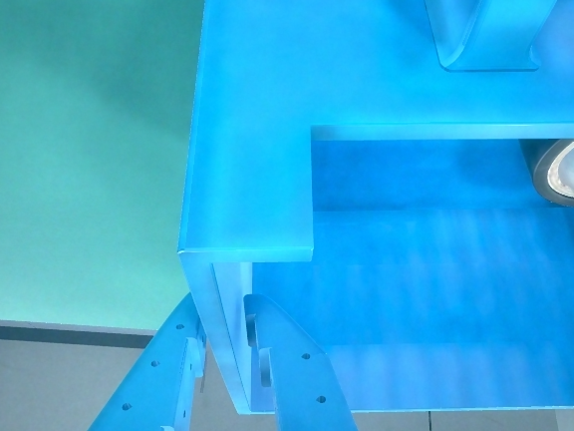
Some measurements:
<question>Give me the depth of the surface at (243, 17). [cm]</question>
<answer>8.7 cm</answer>
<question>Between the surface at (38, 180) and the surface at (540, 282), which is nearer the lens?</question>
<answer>the surface at (540, 282)</answer>
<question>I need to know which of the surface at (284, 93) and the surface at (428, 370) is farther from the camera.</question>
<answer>the surface at (428, 370)</answer>
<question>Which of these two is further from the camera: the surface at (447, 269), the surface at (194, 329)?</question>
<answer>the surface at (447, 269)</answer>
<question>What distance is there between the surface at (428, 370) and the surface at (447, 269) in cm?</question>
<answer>3.8 cm</answer>
